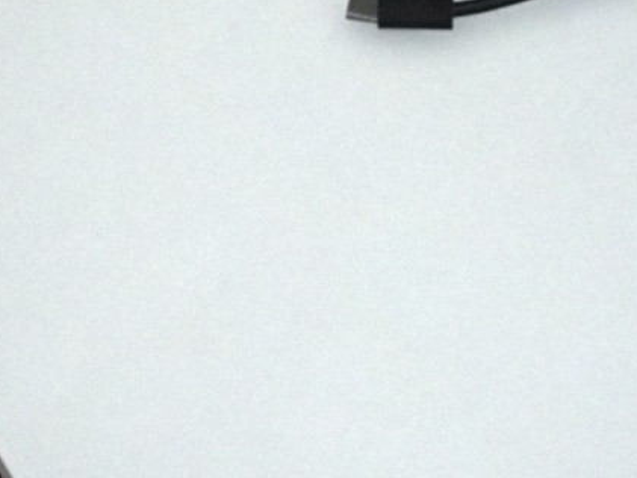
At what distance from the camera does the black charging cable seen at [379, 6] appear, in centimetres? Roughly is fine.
About 101 cm

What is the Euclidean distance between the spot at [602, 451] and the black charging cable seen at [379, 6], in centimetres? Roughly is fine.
About 12 cm

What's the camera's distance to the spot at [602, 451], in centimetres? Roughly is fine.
About 96 cm

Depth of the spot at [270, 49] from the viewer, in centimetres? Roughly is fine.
About 102 cm

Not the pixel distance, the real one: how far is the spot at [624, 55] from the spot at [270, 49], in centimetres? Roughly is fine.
About 8 cm

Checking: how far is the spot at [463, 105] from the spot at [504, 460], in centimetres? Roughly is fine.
About 9 cm

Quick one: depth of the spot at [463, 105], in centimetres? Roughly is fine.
About 101 cm

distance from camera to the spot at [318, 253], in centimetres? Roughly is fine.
About 99 cm

